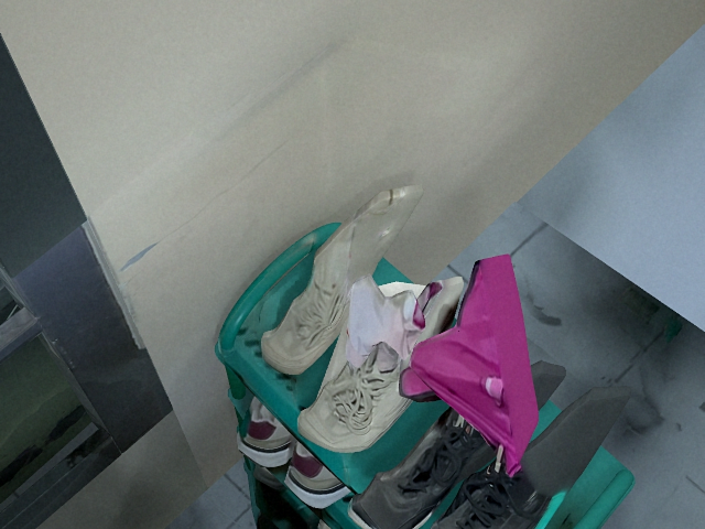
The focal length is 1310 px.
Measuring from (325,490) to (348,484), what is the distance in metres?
0.118

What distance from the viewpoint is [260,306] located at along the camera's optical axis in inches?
72.34

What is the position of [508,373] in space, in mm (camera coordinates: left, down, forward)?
(-194, 135, 1634)

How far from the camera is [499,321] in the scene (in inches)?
65.62

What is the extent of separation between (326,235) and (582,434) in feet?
1.428

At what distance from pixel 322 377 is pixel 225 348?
138 millimetres

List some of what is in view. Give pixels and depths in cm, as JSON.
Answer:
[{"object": "pale pink sock", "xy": [403, 308], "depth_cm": 167.8}]

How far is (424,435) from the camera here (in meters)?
1.660

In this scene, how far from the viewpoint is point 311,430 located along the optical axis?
1.716m

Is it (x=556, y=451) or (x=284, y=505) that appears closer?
(x=556, y=451)

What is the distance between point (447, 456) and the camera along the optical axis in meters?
1.646

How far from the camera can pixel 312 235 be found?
1.790 meters

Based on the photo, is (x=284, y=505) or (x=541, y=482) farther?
(x=284, y=505)

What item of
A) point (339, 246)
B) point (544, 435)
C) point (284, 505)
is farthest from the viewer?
point (284, 505)

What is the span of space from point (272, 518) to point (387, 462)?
0.392 m

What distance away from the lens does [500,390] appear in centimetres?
162.6

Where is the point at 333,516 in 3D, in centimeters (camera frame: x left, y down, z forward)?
(2.8, 36.5, 190.2)

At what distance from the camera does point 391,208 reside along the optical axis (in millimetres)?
1816
